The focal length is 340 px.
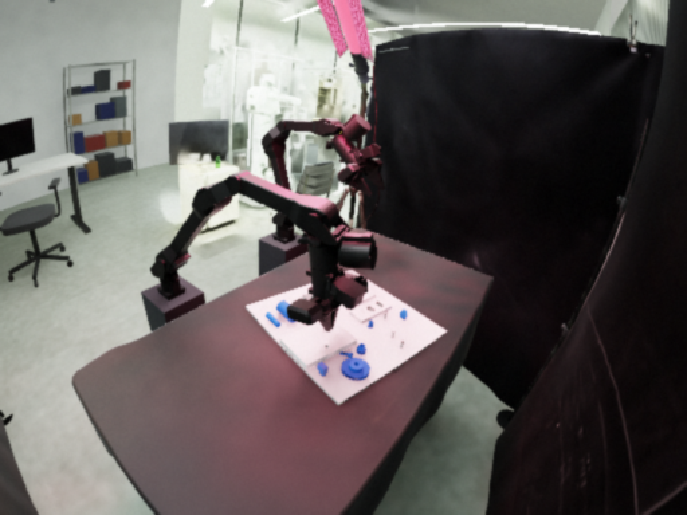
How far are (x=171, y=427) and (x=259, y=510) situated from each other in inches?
9.02

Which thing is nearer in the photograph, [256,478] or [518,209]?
[256,478]

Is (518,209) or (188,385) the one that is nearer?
(188,385)

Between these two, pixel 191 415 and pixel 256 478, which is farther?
pixel 191 415

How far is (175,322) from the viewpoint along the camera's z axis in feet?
2.54

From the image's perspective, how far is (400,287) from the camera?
1045 millimetres

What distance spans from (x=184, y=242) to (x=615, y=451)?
1083 mm

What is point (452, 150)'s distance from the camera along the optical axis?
1.67 m

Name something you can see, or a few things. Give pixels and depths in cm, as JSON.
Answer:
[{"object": "large blue gear", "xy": [348, 369], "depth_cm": 69.5}]

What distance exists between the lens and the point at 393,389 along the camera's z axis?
675mm

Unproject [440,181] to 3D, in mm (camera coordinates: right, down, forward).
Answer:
(538, -419, 1785)

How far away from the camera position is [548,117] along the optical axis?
1.12m

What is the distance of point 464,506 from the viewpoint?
102.7cm

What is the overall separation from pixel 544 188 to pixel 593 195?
0.23 meters

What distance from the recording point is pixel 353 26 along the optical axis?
747mm

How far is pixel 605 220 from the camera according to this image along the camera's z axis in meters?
0.99

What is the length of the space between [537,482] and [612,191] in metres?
1.02

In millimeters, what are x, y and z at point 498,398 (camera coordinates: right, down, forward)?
(822, 751, 1556)
